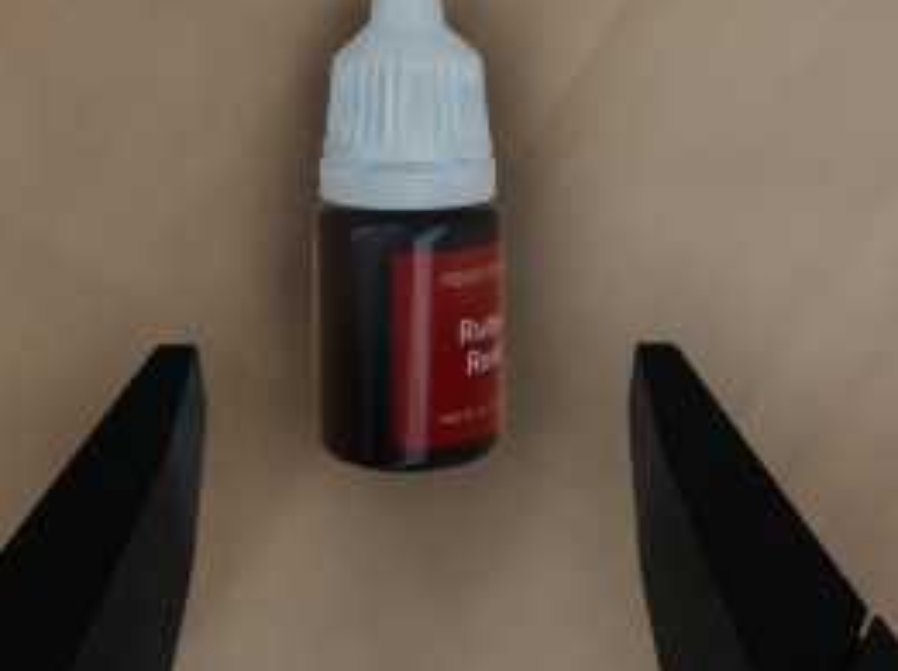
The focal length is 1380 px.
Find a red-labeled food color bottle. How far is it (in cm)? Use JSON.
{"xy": [442, 369], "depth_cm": 13.0}
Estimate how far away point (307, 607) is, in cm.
15.3
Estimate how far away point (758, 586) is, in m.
0.100
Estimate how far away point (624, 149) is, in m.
0.144
